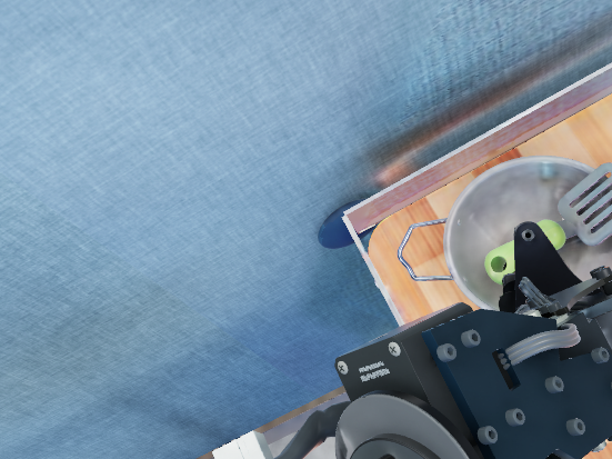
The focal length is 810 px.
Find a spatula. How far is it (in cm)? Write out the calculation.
Pixel: (580, 227)
Endpoints: (571, 188), (610, 235)
Size in pixels = √((610 − 571)² + (235 − 188)²) = 61 px
Actual size ≈ 3.3 cm
Distance = focal length × actual size ÷ size in pixels = 810 × 3.3 ÷ 61 = 43.8 cm
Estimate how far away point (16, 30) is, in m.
0.37
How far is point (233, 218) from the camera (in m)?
0.56
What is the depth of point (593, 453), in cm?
42.0
